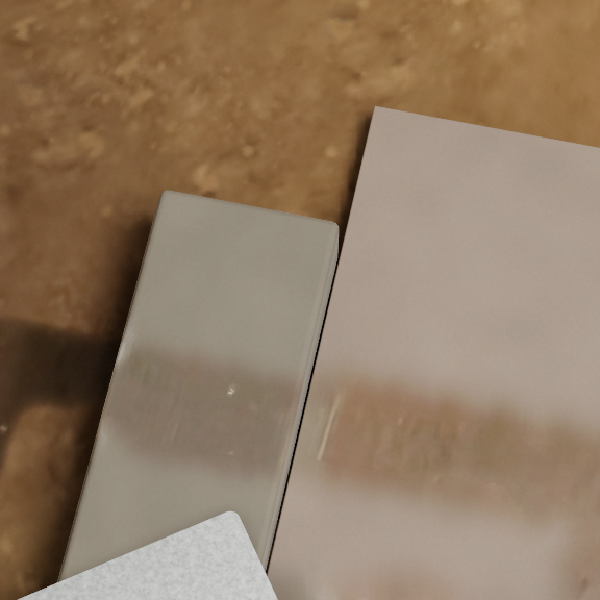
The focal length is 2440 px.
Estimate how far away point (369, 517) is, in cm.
148.5
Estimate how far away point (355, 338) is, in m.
1.53
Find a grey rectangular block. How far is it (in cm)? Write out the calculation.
Pixel: (219, 263)
Endpoints: (110, 382), (298, 425)
Span in the image = sqrt((298 - 110)^2 + (425 - 382)^2) = 193 px
Actual span: about 11.8 cm
Depth = focal length * actual span / span in the image = 2440 * 11.8 / 193 = 149.2 cm
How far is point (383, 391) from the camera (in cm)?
151.8
